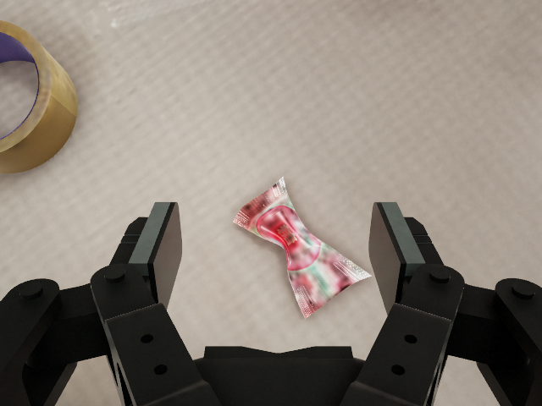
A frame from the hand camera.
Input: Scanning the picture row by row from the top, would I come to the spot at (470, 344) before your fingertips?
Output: No.
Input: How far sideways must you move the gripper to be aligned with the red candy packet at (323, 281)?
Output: 0.033 m to the right.
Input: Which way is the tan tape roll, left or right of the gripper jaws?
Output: Left.
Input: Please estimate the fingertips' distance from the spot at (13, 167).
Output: Around 0.241 m.
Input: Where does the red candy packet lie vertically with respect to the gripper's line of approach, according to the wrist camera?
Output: 0.115 m down.
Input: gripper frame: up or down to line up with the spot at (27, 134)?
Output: Down.
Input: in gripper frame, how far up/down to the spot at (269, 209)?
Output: 0.076 m down.
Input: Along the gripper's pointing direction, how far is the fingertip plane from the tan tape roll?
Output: Around 0.174 m.
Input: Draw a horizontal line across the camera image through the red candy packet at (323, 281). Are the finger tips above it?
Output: Yes.
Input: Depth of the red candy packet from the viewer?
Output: Around 0.331 m.
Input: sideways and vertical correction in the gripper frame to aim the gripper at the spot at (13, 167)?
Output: 0.172 m to the left; 0.051 m down.
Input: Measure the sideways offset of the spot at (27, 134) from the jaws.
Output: 0.151 m to the left.
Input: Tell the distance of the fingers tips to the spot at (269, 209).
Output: Around 0.165 m.
